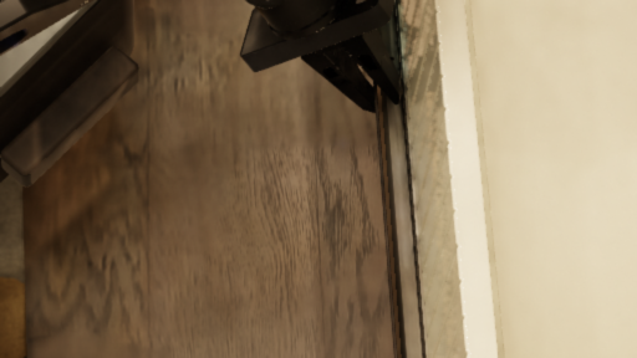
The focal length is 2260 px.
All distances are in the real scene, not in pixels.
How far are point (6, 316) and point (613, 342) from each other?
0.514 metres

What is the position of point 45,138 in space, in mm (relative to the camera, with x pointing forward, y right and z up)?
(1554, -188, 28)

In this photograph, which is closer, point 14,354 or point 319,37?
point 319,37

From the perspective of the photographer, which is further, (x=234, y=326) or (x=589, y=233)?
(x=234, y=326)

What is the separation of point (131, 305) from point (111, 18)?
0.816ft

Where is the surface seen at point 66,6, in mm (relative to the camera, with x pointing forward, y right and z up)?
(1132, -126, 86)

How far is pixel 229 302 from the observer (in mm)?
1700

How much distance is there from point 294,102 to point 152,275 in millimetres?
183

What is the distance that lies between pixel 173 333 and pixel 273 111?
20.1cm

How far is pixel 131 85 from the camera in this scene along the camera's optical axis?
5.221 ft

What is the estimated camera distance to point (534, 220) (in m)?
1.395

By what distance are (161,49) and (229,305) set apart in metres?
0.222

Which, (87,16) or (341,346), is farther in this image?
(341,346)

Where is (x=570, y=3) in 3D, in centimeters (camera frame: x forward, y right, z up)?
(146.0, 16.3, 11.4)

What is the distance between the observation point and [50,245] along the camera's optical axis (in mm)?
1709

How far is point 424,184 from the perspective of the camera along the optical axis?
1383mm

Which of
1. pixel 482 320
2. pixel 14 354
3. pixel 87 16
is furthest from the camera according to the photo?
pixel 14 354

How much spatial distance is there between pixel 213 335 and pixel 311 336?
0.074 m

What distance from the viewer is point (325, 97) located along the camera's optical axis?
1.776 metres

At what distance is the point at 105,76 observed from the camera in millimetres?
1577

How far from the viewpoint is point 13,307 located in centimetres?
167.9

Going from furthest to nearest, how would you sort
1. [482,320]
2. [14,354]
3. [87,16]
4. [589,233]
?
[14,354] > [87,16] > [589,233] > [482,320]

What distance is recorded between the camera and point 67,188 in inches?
68.08
